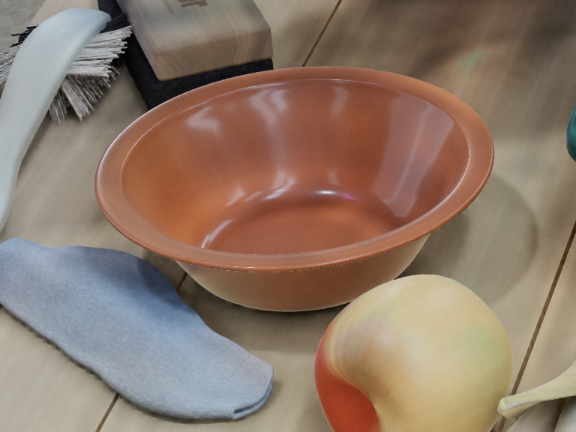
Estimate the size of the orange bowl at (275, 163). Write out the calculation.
Actual span ~ 15.9 cm
Opposite edges: (94, 188), (482, 188)
Span in the image = 482 - 94 = 388 px
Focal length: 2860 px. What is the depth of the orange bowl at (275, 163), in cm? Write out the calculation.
Distance from the camera = focal length * actual span / span in the image = 2860 * 15.9 / 388 = 117.2 cm
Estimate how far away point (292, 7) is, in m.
1.395
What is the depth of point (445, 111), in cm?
119.7
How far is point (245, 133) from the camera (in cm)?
122.7
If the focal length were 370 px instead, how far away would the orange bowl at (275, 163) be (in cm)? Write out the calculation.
Distance from the camera = focal length * actual span / span in the image = 370 * 15.9 / 388 = 15.2 cm
